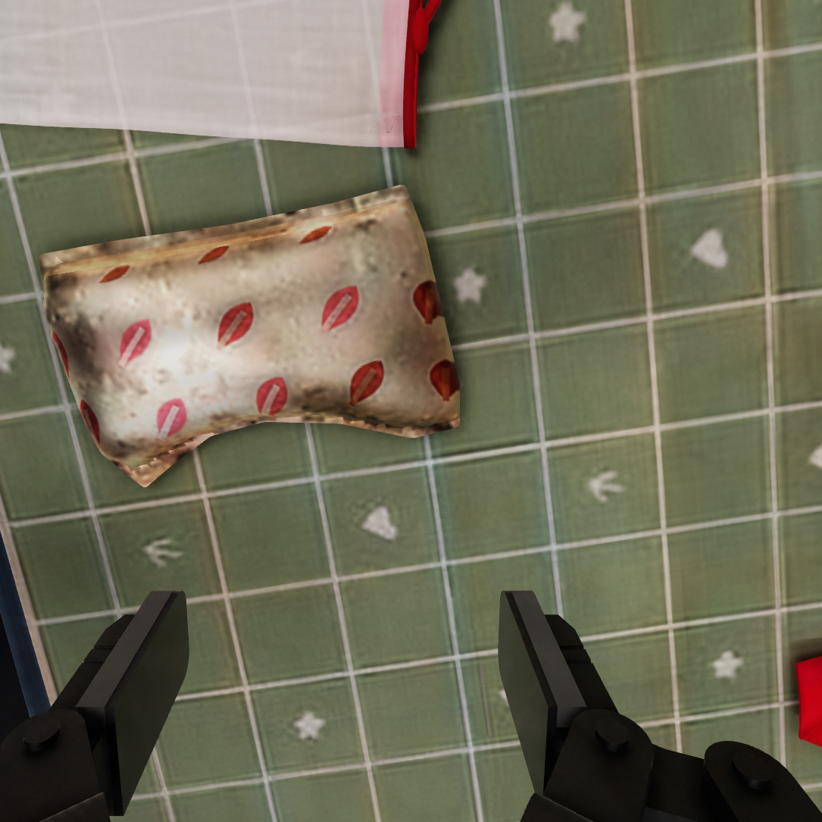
[INFO] the spot at <150, 203> lateral offset from jaws (metres; count right as positive): -0.08
[INFO] fingers to the gold package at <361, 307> forward along the approach axis (metres): 0.10
[INFO] finger-to-spot at <768, 599> gap (metres): 0.24
[INFO] remaining stroke from the jaw tips to the spot at <150, 203> (metres): 0.12
[INFO] gripper-frame in-plane TCP move to the gold package (metres; use signs: + is right and up): 0.00, 0.06
